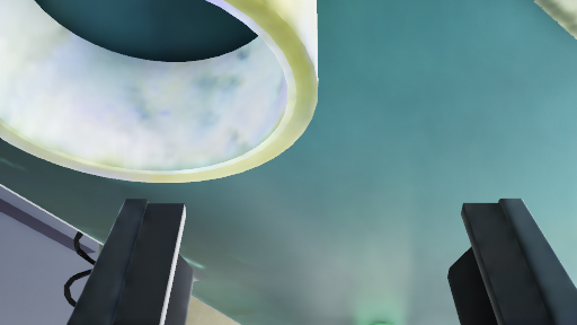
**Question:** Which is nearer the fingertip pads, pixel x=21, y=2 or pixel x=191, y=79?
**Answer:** Pixel x=191, y=79

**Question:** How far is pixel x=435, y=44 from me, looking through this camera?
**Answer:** ~7.8 in

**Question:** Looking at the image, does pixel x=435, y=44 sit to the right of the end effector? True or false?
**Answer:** True

